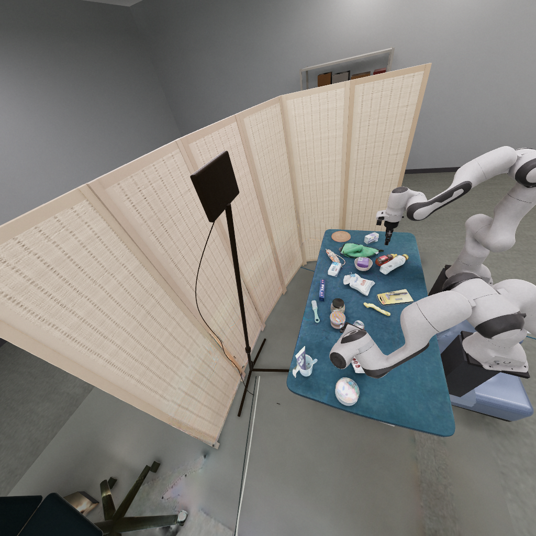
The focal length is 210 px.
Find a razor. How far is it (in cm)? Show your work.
Pixel: (393, 296)
Edge pixels: (377, 299), (410, 295)
Apparent span = √((410 - 377)² + (299 - 295)²) = 33 px
Real span ≈ 19.4 cm
Depth = focal length · real span / apparent span = 210 · 19.4 / 33 = 123.5 cm
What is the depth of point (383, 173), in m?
1.866
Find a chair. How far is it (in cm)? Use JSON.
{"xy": [71, 523], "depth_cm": 104.7}
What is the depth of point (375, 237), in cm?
166.5
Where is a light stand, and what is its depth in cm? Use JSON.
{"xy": [216, 186], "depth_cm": 70.0}
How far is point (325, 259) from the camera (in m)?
1.652
